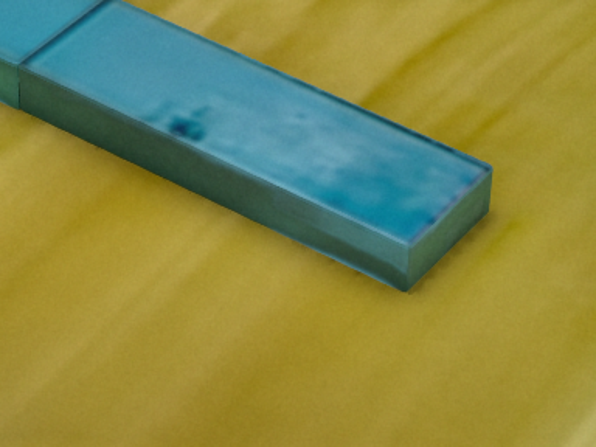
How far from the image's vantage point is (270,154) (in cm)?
48.9

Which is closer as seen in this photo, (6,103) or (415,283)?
(415,283)

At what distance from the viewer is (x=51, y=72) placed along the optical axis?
1.658 feet

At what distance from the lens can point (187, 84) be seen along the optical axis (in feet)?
1.652

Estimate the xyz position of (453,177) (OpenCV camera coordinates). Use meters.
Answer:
(0.028, -0.008, 0.485)

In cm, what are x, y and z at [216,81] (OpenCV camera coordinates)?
(-1.5, -2.7, 50.5)

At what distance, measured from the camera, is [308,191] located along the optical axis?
0.481m

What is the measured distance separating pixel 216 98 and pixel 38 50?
3.7cm

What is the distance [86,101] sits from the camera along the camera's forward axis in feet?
1.643

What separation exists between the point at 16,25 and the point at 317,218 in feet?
0.253

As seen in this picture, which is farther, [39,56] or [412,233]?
[39,56]

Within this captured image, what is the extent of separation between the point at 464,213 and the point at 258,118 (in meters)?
0.043

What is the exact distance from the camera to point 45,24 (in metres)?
0.517

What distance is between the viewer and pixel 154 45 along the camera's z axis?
51.3cm

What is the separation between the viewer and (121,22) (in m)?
0.518

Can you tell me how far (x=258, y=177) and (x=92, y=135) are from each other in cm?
3.9
